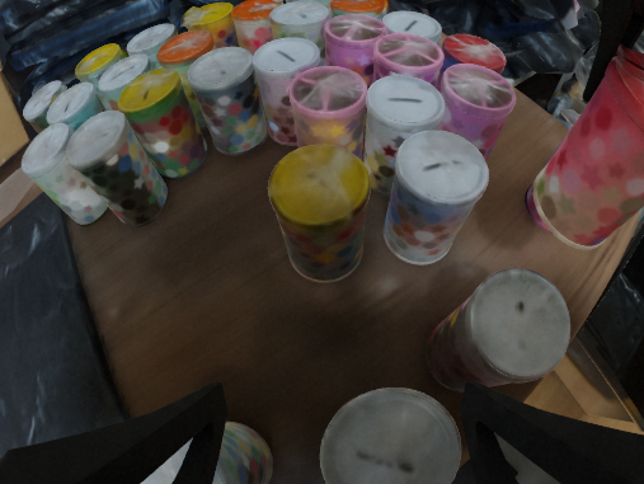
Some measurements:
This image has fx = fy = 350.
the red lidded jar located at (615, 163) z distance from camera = 4.3 inches.
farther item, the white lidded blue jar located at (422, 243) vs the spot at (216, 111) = The spot at (216, 111).
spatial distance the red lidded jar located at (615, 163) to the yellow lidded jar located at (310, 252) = 7.2 inches.
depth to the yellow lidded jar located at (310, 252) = 8.8 inches.
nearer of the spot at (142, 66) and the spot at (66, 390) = The spot at (66, 390).
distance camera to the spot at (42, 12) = 9.6 inches.
